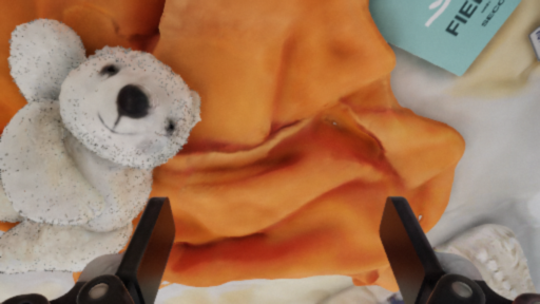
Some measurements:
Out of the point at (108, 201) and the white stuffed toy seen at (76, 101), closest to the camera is the white stuffed toy seen at (76, 101).
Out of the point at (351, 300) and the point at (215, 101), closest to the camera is the point at (215, 101).
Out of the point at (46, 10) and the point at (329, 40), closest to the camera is the point at (46, 10).
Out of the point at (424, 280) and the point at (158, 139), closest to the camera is the point at (424, 280).
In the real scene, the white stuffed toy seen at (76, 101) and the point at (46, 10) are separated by 8 cm, point to point.
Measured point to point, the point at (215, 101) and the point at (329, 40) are 9 cm apart.
